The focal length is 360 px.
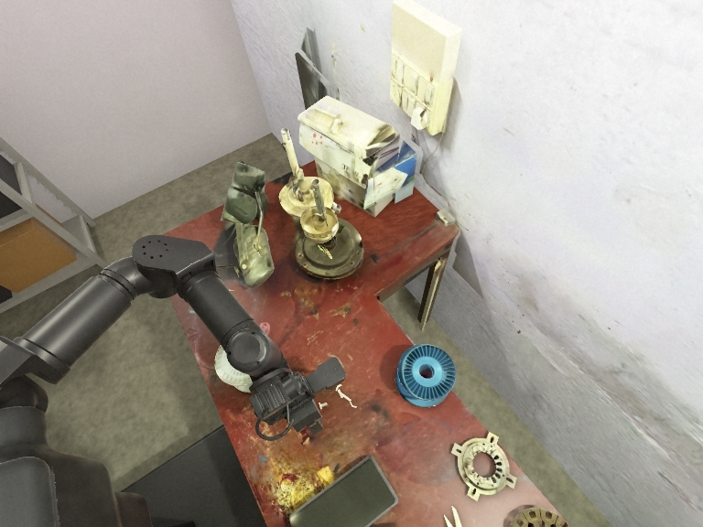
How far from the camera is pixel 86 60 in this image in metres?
1.70

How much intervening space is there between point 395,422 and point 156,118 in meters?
2.09

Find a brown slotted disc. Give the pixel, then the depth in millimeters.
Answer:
(550,518), 730 millimeters

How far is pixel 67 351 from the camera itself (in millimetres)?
578

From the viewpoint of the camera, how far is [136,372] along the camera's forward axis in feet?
5.72

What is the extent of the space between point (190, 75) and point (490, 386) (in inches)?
87.84

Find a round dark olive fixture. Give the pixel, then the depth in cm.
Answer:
(335, 247), 105.1 cm

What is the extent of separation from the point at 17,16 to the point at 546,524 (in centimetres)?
245.4

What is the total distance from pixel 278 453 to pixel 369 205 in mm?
727

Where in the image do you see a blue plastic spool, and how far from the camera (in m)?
(431, 389), 0.819 m

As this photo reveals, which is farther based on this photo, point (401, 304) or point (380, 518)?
point (401, 304)

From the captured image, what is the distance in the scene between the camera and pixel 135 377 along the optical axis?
1.73 meters

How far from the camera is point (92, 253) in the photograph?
6.277 feet

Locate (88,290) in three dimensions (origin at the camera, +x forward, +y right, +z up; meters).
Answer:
(0.623, -0.455, -0.047)

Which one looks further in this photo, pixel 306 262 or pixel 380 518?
pixel 306 262

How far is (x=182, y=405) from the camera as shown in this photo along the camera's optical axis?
5.414ft

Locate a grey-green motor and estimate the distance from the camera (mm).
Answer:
(258, 254), 1014 mm

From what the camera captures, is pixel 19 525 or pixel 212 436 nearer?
pixel 19 525

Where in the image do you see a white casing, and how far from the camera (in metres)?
(334, 129), 0.963 metres

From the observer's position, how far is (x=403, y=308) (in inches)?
71.57

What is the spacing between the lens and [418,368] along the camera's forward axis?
84.3cm

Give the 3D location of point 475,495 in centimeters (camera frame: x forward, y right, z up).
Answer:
(77.6, 26.7, -50.0)
